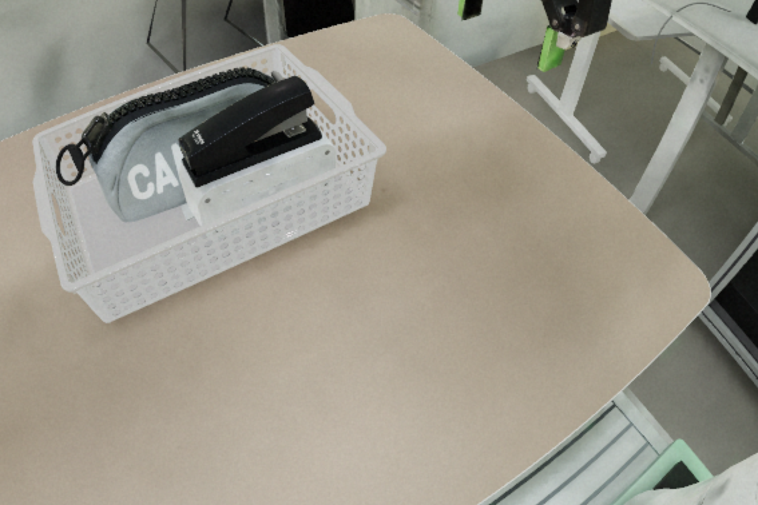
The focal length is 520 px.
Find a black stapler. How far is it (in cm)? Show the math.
Location: (225, 146)
Endpoints: (183, 155), (313, 104)
Apparent size = √((313 - 183)² + (155 - 104)²) = 140 px
True size ≈ 11.5 cm
Distance = focal length × true size / apparent size = 520 × 11.5 / 140 = 42.7 cm
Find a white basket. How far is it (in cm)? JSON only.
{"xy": [161, 267], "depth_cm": 39.1}
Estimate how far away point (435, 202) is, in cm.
50.4
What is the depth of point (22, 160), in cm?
54.5
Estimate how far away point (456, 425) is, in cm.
35.2
